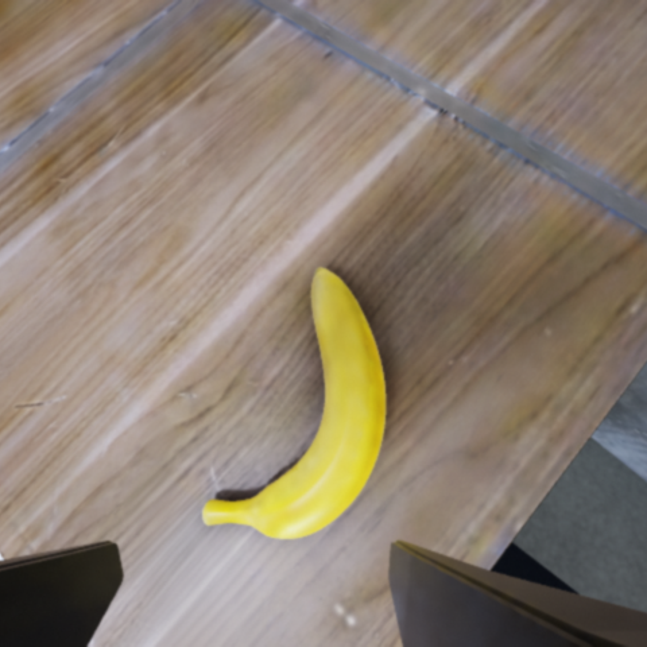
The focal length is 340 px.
How far left or right of the fingertips is the yellow toy banana at (336, 445)?
=> right: 1.0 in
How far left or right of the fingertips is the surface at (307, 380)?
=> right: 0.4 in
How far left or right of the fingertips is the surface at (179, 266)?
=> left: 3.4 in
How far left or right of the fingertips is the surface at (64, 200)?
=> left: 7.6 in
How much up-down offset separates the surface at (64, 200) from the TCP's approach line in the tool frame?
=> up: 4.0 in
how far do I still have to push forward to be even with the yellow toy banana at (336, 445)
=> 3.6 in
